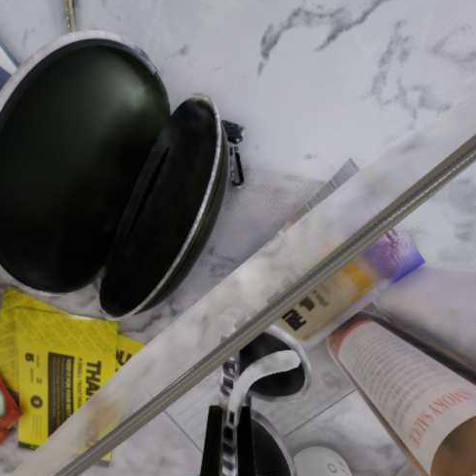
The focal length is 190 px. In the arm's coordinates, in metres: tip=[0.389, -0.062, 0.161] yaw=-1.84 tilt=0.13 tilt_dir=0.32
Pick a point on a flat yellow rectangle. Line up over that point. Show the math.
Flat yellow rectangle: at (8, 363)
Where the gripper would land: (236, 349)
Error right in the picture: about -0.223 m
Error up in the picture: about -0.026 m
Picture right, in the arm's axes = (cos(yaw), sin(yaw)) = (cos(-1.84), sin(-1.84)) = (-0.266, -0.964)
Picture up, in the arm's axes = (-sin(yaw), cos(yaw)) = (0.964, -0.266)
Move = error right * picture right + error up * picture up = -0.223 * (-0.266, -0.964) + (-0.026) * (0.964, -0.266) = (0.034, 0.222) m
Target = tip + move = (0.389, -0.062) + (0.034, 0.222) = (0.423, 0.160) m
Length of the move = sqrt(0.034^2 + 0.222^2) = 0.225 m
Already lined up (within 0.02 m)? 0.225 >= 0.02, so no
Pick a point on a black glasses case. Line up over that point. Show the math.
Black glasses case: at (139, 174)
Where the gripper would land: (236, 349)
Error right in the picture: about -0.071 m
Error up in the picture: about 0.142 m
Picture right, in the arm's axes = (cos(yaw), sin(yaw)) = (cos(-1.84), sin(-1.84)) = (-0.266, -0.964)
Picture up, in the arm's axes = (-sin(yaw), cos(yaw)) = (0.964, -0.266)
Move = error right * picture right + error up * picture up = -0.071 * (-0.266, -0.964) + 0.142 * (0.964, -0.266) = (0.156, 0.031) m
Target = tip + move = (0.389, -0.062) + (0.156, 0.031) = (0.545, -0.031) m
Length of the move = sqrt(0.156^2 + 0.031^2) = 0.159 m
Already lined up (within 0.02 m)? 0.159 >= 0.02, so no
